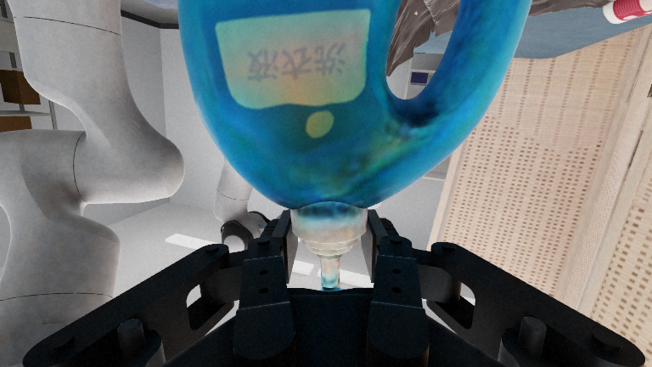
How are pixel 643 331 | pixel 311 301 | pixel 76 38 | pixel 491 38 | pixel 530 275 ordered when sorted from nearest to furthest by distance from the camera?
1. pixel 311 301
2. pixel 491 38
3. pixel 76 38
4. pixel 643 331
5. pixel 530 275

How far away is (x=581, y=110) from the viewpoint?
1037mm

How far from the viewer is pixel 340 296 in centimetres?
8.2

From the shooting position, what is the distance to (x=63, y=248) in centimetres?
33.9

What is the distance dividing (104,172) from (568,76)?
136.8 centimetres

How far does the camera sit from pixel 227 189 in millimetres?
906

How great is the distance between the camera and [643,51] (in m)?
0.95

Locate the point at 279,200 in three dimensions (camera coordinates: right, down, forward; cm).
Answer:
(-2.0, 0.7, 12.5)

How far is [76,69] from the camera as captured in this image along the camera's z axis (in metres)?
0.36

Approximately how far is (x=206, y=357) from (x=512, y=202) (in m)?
1.37

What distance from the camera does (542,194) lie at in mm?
1143

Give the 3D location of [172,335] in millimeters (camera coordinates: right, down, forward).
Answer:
(-46, 45, 86)

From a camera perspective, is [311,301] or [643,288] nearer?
[311,301]

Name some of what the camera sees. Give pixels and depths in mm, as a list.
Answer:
- blue pump bottle [266, 59]: 98 mm

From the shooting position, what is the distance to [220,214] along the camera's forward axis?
3.077 feet

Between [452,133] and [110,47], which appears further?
[110,47]

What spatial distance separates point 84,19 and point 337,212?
1.444 ft

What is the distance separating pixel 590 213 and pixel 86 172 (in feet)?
4.94
